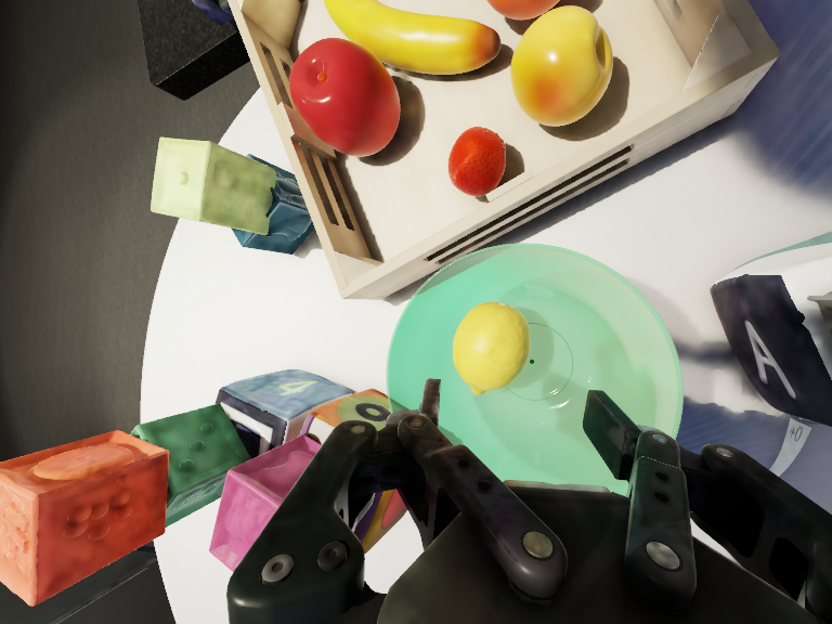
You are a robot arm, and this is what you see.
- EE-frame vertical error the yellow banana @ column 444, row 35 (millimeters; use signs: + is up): +216
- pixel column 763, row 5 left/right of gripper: right
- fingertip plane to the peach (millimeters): 58
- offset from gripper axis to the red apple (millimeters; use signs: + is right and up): [-115, +168]
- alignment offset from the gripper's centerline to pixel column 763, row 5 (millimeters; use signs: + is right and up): [+157, +214]
